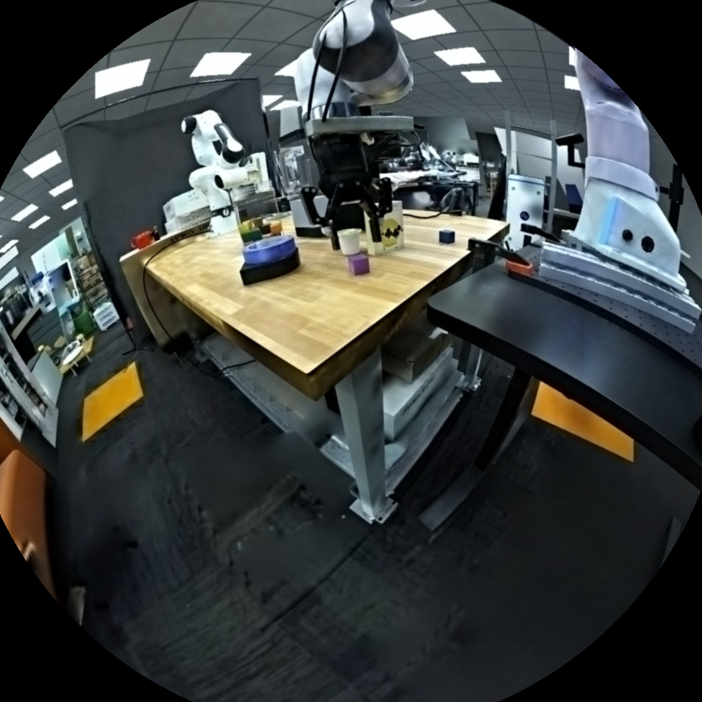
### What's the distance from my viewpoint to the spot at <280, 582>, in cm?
57.1

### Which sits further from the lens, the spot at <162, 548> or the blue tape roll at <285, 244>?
spot at <162, 548>

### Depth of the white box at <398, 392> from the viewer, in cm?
81.9

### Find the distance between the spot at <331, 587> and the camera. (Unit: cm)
56.0

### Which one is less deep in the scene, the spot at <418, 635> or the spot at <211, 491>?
spot at <418, 635>

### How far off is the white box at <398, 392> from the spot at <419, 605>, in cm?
68.7

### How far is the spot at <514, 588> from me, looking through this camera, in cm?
44.6

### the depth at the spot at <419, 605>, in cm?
48.2

